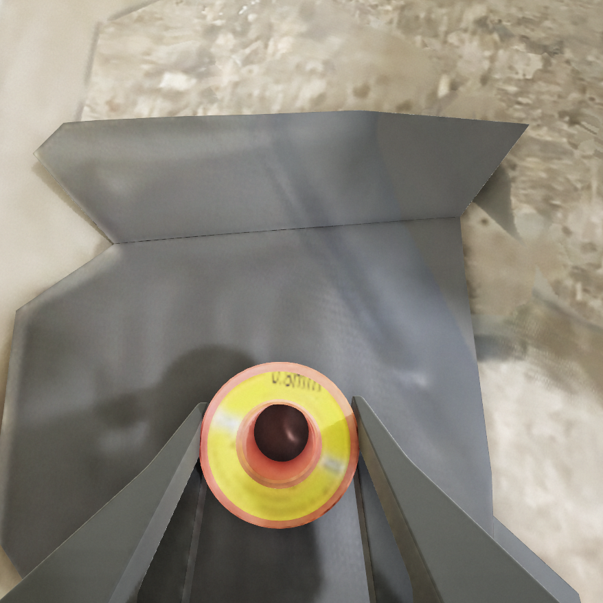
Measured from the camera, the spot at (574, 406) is 7 in away.
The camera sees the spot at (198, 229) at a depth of 7 in.
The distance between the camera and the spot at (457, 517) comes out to 3 in.
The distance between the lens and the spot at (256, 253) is 7 in.
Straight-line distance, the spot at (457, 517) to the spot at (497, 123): 6 in.
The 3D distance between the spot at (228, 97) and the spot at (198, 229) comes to 3 in.
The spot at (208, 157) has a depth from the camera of 7 in.
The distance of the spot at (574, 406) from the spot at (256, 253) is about 6 in.
